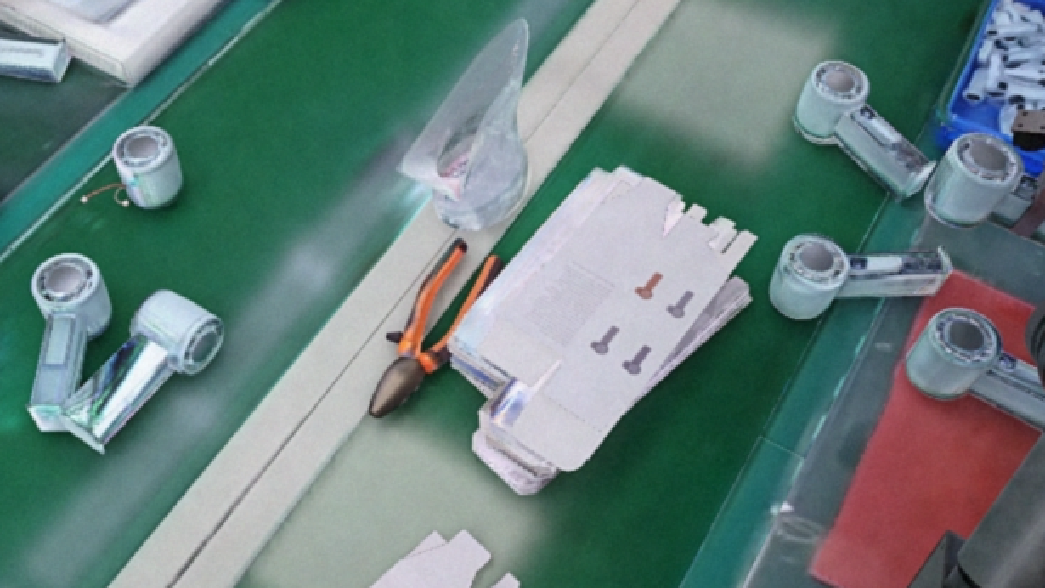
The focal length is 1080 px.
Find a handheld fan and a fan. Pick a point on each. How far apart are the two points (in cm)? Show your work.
Handheld fan: pixel (993, 169), depth ~ 88.9 cm
Fan: pixel (96, 415), depth ~ 89.3 cm
Gap across the image ~ 76.5 cm
Depth gap = 89.3 - 88.9 = 0.4 cm
Distance = sqrt(gap across the image**2 + depth gap**2) = sqrt(76.5**2 + 0.4**2) = 76.5 cm
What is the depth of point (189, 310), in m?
0.937
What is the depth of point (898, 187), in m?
1.063
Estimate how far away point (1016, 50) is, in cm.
114.6
